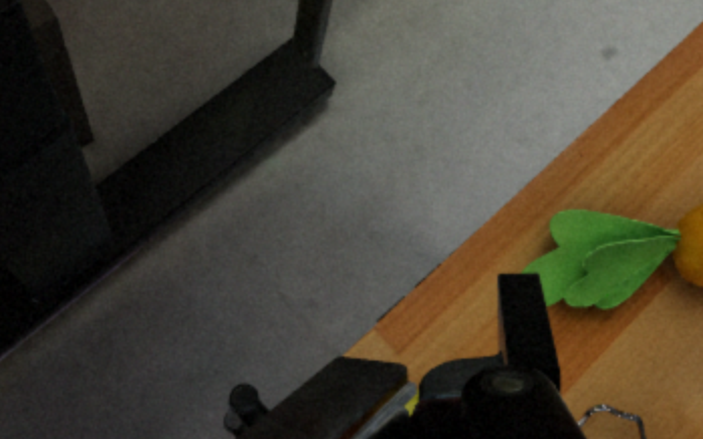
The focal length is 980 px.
Please report the distance between the lens and the spot at (397,236). From the lens, the spot at (397,236) is about 102.2 centimetres away.
Can you measure the spot at (522,39) to the spot at (397,236)? Straight-line distance, the spot at (522,39) to the spot at (397,236): 28.0 centimetres.
Give the depth of the spot at (208,270) relative to the camera. The spot at (208,270) appears at a camera distance of 98.6 centimetres.
Work out how far the spot at (339,242) is from the camera's viewpoint. Looking through the camera, the spot at (339,242) is about 101.1 centimetres away.
If I'm looking through this camera, how far away is the spot at (407,258)? The spot at (407,258) appears at a camera distance of 101.7 centimetres.
Distance between the spot at (208,270) and the spot at (335,268) please The spot at (208,270) and the spot at (335,268) sit about 12.3 centimetres from each other.
Work out how far the spot at (522,39) is from the camera's viewpoint. Along the camera's viewing axis, the spot at (522,39) is 110.4 centimetres out.
How far from the camera would you say the spot at (486,216) is? From the look of it, the spot at (486,216) is 104.1 centimetres from the camera.
